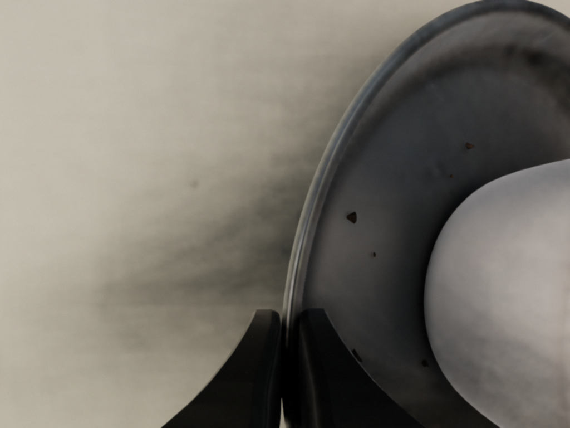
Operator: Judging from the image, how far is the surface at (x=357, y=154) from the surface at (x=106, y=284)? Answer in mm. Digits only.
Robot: 92
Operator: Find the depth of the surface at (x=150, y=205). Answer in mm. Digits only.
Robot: 171
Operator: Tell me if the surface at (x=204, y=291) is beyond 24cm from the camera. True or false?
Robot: False.
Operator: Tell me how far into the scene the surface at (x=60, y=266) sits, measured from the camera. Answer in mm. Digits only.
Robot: 157
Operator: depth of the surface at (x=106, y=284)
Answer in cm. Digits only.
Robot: 16.5
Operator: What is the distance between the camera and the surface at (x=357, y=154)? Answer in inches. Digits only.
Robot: 5.7
